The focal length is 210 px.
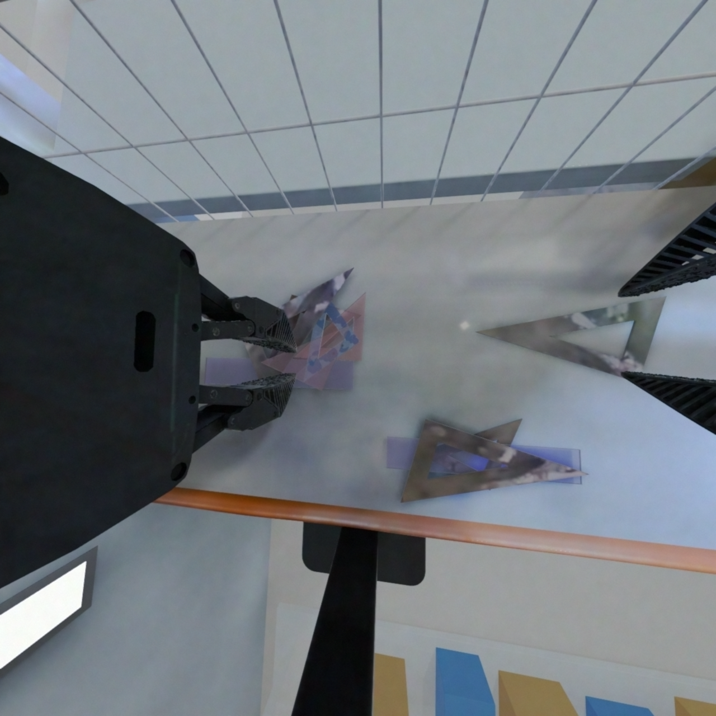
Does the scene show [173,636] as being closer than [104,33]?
No

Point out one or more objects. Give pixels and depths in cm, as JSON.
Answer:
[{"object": "pink triangle ruler", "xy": [330, 343], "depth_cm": 20.1}, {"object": "purple straight ruler", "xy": [239, 370], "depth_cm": 21.7}]

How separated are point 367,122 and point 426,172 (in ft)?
0.292

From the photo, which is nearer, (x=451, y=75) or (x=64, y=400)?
(x=64, y=400)

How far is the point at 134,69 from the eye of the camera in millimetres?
272

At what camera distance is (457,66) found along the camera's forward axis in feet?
0.711

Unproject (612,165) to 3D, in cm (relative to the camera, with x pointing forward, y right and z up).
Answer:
(19.3, 23.7, 17.9)

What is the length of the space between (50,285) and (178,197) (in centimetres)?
31.5

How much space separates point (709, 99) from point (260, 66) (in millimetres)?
450

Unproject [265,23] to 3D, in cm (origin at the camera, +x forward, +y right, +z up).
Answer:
(25.1, -11.2, 40.5)

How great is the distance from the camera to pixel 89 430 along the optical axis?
0.150 feet

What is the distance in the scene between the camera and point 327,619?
52.6 cm

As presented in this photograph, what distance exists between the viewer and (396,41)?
8.96 inches

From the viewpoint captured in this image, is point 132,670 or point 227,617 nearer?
point 132,670

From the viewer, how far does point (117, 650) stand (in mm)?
561

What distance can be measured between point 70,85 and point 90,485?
57.5 centimetres

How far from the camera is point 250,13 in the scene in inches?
10.04

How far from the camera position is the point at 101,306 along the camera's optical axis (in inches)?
1.86
